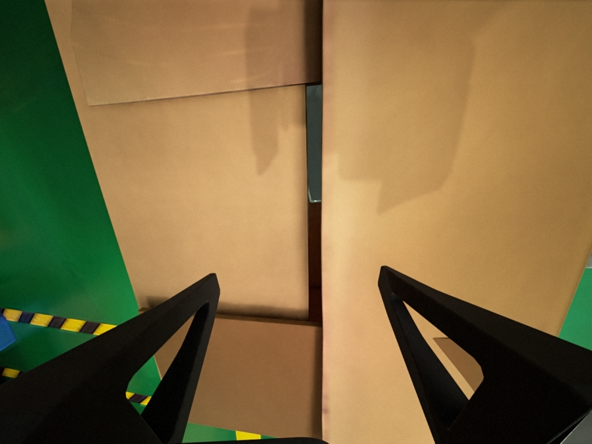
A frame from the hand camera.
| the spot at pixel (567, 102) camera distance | 119 millimeters |
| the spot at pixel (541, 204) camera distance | 136 millimeters |
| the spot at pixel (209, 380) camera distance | 232 millimeters |
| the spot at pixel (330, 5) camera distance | 113 millimeters |
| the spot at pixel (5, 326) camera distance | 814 millimeters |
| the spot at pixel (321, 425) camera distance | 230 millimeters |
